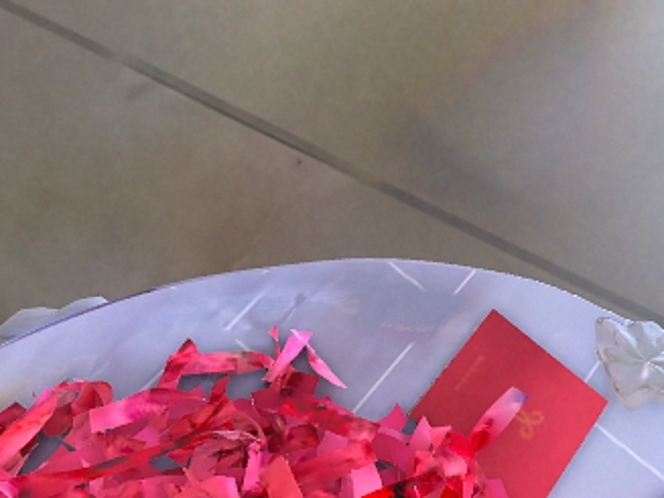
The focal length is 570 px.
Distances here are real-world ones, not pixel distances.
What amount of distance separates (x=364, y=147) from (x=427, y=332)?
112.5cm

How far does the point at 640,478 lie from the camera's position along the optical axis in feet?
1.695

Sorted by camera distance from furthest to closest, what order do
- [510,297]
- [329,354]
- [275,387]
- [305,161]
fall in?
[305,161], [510,297], [329,354], [275,387]

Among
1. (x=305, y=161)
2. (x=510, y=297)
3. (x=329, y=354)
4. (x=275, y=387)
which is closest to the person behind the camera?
(x=275, y=387)

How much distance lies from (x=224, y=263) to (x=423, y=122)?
0.698 meters

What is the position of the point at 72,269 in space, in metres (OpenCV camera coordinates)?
(-0.621, 0.053, 1.427)

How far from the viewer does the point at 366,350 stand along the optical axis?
1.795 feet

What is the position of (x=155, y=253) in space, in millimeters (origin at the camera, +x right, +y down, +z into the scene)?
(-433, 14, 1458)

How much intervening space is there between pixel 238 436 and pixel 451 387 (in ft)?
0.708

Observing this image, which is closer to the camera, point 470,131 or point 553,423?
point 553,423

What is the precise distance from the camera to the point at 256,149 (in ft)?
5.236

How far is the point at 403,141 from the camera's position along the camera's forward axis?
1.641 m

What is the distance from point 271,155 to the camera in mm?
1592

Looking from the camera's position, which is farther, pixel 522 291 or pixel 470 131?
pixel 470 131

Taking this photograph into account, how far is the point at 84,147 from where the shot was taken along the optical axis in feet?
5.121

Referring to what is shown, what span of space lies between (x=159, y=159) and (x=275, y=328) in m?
1.138

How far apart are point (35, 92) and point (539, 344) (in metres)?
1.533

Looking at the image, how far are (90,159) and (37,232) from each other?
0.759 ft

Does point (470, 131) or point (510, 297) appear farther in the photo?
point (470, 131)

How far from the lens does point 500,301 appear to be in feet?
1.893

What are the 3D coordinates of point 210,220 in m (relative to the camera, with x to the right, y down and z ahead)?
(-0.307, -0.069, 1.503)

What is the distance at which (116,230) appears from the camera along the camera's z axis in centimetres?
147.4

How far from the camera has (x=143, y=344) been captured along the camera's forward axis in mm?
536
